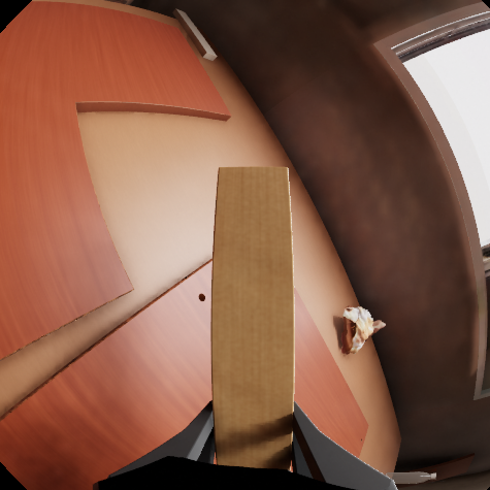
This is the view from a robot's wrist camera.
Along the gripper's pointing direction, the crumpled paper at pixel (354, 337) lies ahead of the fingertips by 11.4 inches.
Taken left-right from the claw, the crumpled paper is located 7.9 inches to the right.
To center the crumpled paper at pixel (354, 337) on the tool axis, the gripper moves 7.9 inches to the right and 5.8 inches down.
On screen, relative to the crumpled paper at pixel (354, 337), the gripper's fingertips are lower.
